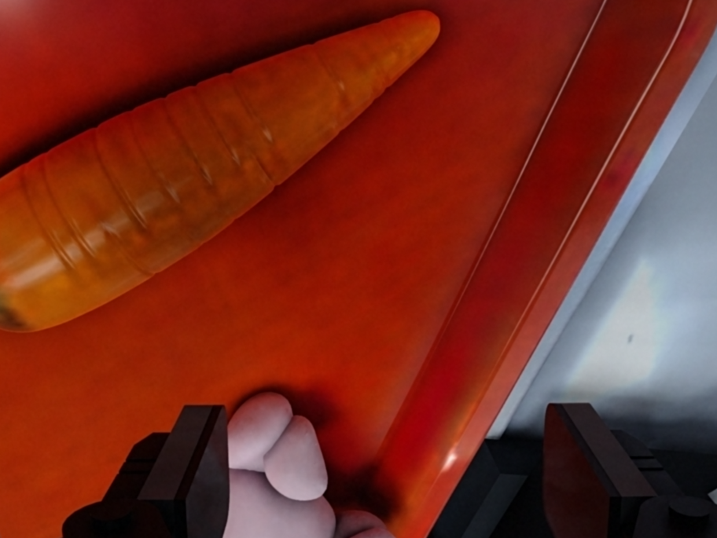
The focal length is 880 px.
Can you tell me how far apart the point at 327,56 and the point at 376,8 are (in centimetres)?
2.1

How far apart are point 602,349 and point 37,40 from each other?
0.179 metres

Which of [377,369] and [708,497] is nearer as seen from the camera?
[377,369]

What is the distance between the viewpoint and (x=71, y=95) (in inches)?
6.59

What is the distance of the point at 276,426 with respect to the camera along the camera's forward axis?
216 millimetres

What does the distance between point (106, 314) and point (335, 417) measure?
70 millimetres

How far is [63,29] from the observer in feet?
0.525

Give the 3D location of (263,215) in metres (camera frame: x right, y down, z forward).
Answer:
(-0.021, -0.012, 0.193)

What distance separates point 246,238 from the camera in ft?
0.643

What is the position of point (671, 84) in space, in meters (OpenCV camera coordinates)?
(0.065, -0.038, 0.181)

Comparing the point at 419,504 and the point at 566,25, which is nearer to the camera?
the point at 566,25

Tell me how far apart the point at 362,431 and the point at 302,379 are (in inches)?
1.11

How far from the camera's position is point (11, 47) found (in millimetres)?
160

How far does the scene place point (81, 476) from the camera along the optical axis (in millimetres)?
226

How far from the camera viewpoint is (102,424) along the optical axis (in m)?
0.218

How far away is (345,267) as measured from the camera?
20.7 centimetres

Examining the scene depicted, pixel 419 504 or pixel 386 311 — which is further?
pixel 419 504
